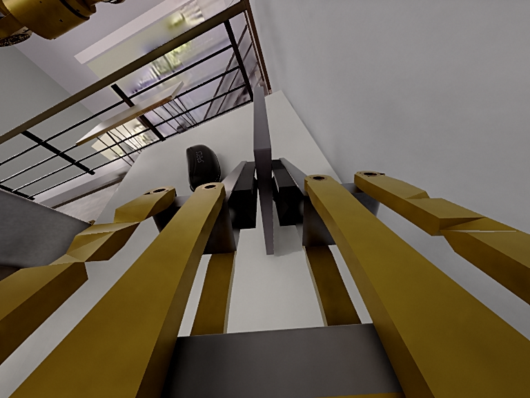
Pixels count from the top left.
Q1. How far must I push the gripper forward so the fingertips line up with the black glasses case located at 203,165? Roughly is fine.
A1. 8 in

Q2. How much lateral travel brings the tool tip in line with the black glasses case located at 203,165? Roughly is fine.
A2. 5 in left

